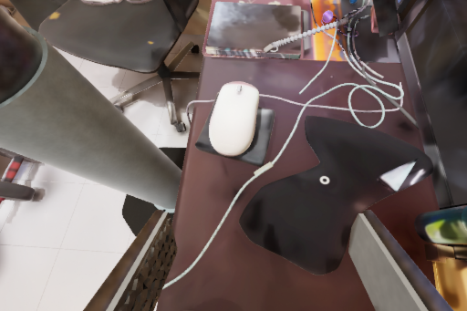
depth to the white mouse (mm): 276
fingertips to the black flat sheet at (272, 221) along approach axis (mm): 140
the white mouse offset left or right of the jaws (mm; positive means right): -32
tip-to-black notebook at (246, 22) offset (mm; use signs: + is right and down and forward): [-22, -132, 418]
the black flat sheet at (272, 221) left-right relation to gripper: right
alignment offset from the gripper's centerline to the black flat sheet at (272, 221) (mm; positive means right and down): [18, 122]
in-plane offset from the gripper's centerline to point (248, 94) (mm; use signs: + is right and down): [-14, -23]
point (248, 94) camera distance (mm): 304
